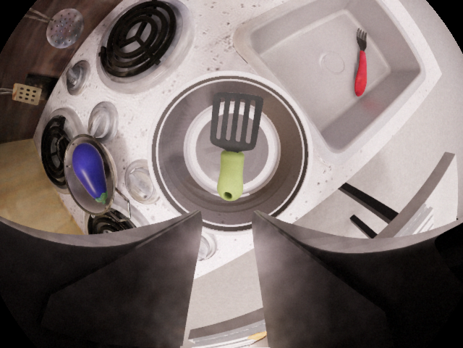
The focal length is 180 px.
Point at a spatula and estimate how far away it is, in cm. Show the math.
Location: (226, 185)
Edge pixels: (229, 200), (238, 92)
Size in the image = sqrt((238 - 229)^2 + (200 - 92)^2) = 108 px
True size: about 8.6 cm
Depth = focal length * true size / size in the image = 180 * 8.6 / 108 = 14.3 cm
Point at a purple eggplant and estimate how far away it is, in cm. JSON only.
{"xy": [91, 178], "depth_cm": 15.8}
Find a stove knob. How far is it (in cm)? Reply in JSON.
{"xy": [137, 184], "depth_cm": 17.4}
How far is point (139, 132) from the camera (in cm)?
17.9
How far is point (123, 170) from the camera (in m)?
0.19
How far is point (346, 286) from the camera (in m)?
0.02
